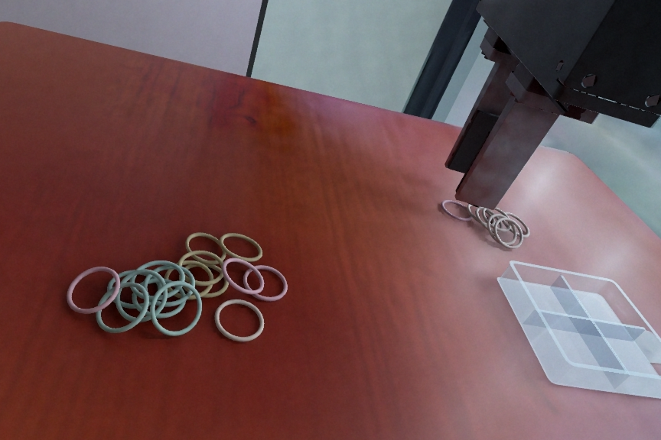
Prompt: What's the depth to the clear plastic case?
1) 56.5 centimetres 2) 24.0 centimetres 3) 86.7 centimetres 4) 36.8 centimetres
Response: 2)

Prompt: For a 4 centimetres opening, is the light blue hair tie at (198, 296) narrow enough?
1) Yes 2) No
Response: 1)

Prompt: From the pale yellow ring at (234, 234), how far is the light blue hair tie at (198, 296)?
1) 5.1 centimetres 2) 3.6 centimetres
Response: 1)

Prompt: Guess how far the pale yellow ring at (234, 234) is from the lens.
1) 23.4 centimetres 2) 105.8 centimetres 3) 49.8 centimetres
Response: 1)

